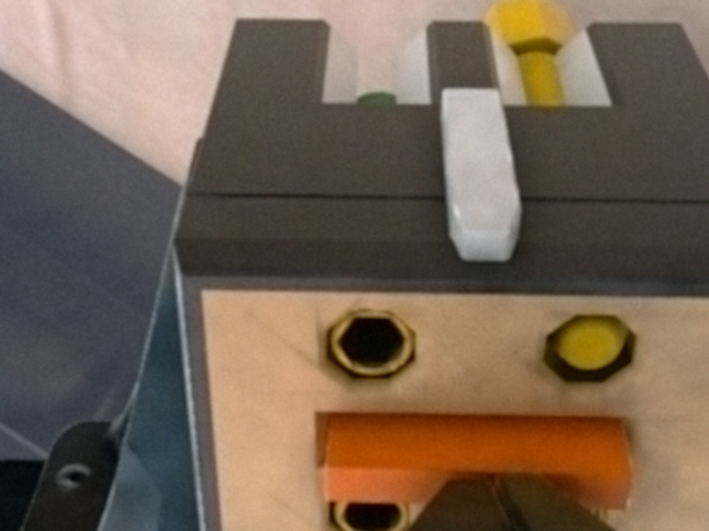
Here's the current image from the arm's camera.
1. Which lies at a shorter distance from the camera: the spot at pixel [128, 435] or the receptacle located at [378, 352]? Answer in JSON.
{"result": "receptacle located at [378, 352]"}
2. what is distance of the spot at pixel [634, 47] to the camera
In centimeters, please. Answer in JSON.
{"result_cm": 14.6}
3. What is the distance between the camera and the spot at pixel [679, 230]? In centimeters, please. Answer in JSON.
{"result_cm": 10.9}
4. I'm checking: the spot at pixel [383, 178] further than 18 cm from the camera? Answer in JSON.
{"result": false}
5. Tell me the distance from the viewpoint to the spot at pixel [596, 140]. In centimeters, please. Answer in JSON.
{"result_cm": 12.5}
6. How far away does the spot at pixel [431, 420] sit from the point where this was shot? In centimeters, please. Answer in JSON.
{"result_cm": 11.4}
